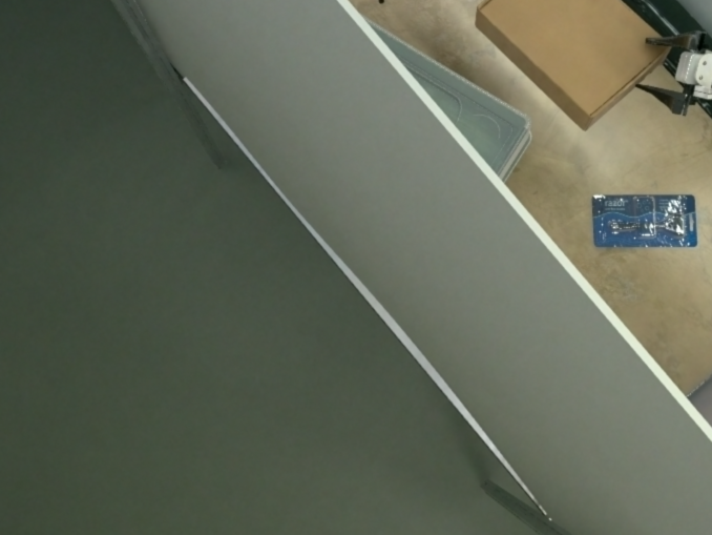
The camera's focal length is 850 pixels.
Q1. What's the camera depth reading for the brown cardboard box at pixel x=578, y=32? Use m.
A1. Approximately 1.39 meters.

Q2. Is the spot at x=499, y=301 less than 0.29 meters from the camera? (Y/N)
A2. N.

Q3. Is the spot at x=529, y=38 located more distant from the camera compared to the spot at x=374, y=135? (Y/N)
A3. Y.

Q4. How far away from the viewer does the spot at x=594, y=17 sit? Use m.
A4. Approximately 1.39 meters.

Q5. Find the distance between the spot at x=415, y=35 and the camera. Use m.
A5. Approximately 1.71 meters.

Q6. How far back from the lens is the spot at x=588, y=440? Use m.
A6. Approximately 0.75 meters.

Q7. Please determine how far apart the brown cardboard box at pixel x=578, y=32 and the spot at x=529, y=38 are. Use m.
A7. Approximately 0.08 meters.

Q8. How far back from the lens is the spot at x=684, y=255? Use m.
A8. Approximately 1.64 meters.

